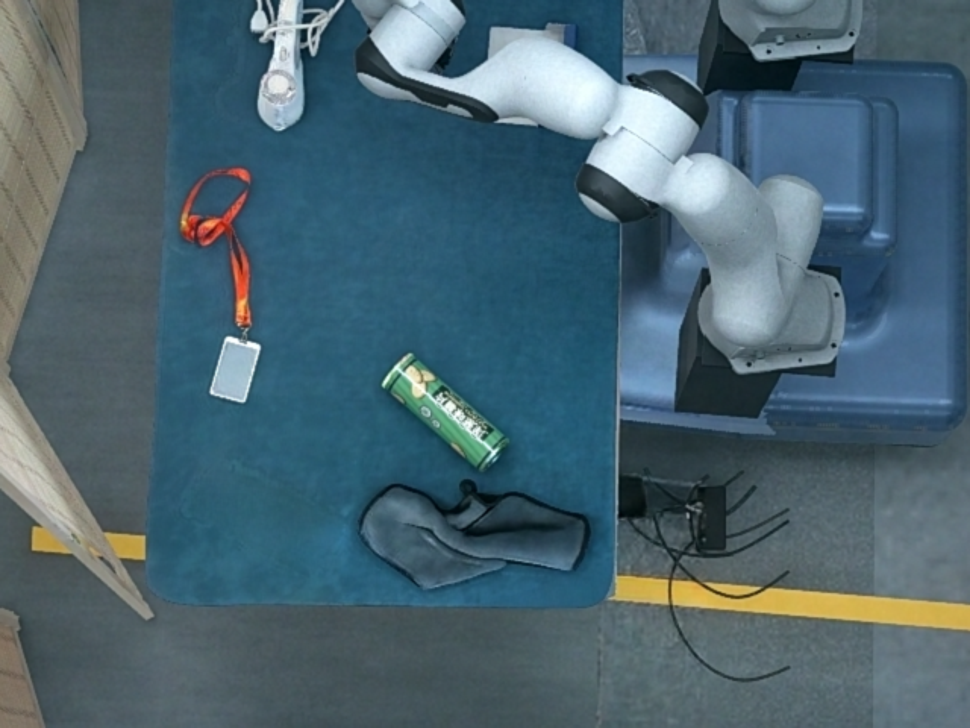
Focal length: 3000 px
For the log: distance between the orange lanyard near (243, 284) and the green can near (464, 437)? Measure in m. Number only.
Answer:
0.42
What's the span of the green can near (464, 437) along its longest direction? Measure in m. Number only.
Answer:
0.20
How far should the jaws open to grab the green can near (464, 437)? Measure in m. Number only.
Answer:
0.06
